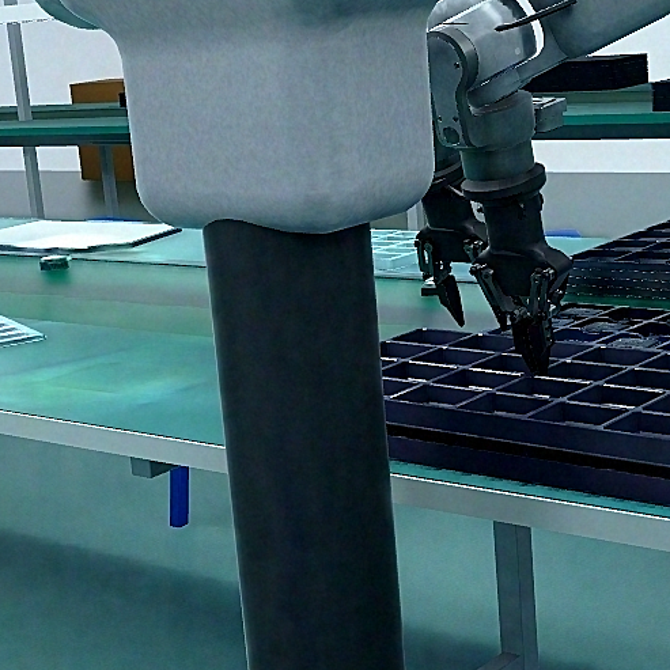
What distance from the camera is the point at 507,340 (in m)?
1.56

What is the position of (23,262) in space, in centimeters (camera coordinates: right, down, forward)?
(-54.3, -12.6, 270.6)

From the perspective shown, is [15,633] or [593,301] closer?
[593,301]

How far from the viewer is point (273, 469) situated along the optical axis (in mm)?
1183

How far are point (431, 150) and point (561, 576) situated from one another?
2.03 m

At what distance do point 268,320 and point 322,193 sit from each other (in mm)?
117

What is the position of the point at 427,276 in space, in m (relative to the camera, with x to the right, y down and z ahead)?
(0.100, -0.063, 1.688)

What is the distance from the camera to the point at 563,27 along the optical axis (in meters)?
1.26

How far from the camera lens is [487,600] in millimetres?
2984

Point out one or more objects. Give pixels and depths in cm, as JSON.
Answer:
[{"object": "white board", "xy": [94, 238], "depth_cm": 282.1}]

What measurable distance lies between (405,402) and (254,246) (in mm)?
269

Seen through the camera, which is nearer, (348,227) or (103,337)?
(348,227)

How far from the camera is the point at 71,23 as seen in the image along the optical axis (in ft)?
5.36

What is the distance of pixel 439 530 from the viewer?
338.6 cm

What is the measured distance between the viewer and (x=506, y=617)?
2258 millimetres

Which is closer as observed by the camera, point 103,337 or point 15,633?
point 103,337

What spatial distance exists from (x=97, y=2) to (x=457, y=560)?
2.21 m

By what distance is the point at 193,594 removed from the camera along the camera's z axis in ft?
10.29
